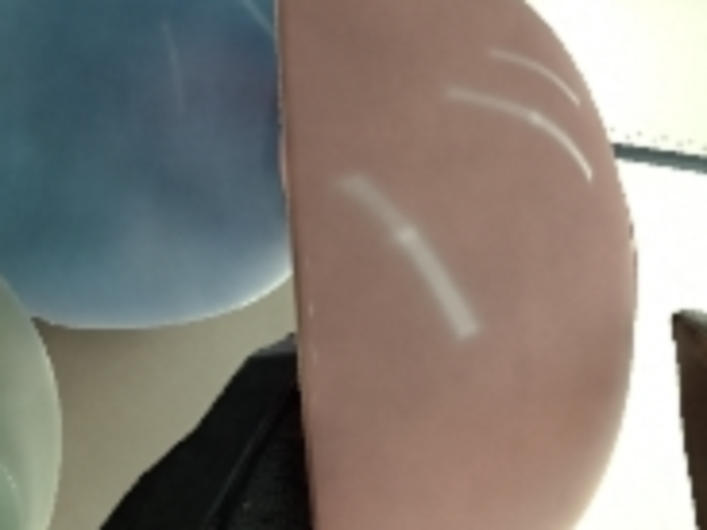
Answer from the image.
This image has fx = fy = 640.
Prompt: Camera-wise, point (x=538, y=427) or point (x=44, y=299), which is closer?
Response: point (x=538, y=427)

Prompt: distance from camera to the pink bowl near (x=496, y=156)? [mm]
Response: 72

Prompt: What's the distance from my viewpoint to point (x=519, y=500)? [mm]
Response: 78

Prompt: Which one is more in the foreground, point (x=589, y=369) or point (x=148, y=412)?
Response: point (x=589, y=369)

Prompt: Estimate the distance from the camera to point (x=90, y=477). [mm]
Response: 233

Prompt: How far into the scene is point (x=596, y=392), counting from the camera? [mm]
Response: 79

